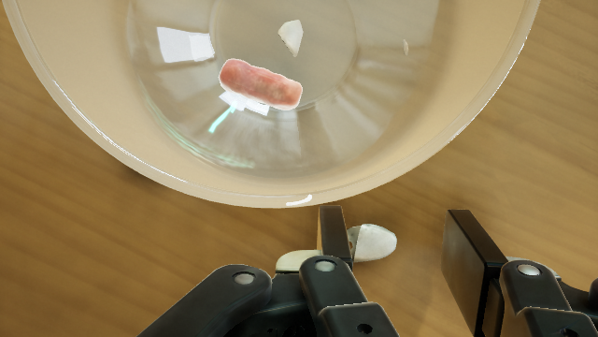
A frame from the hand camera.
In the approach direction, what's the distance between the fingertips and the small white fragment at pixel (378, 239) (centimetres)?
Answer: 0.8cm.
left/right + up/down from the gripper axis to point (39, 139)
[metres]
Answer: 0.117m to the left, 0.027m up.
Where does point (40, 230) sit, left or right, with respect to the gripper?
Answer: Left.
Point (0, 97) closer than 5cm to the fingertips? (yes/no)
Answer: No.
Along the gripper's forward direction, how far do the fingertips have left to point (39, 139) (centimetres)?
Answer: 1.7cm.
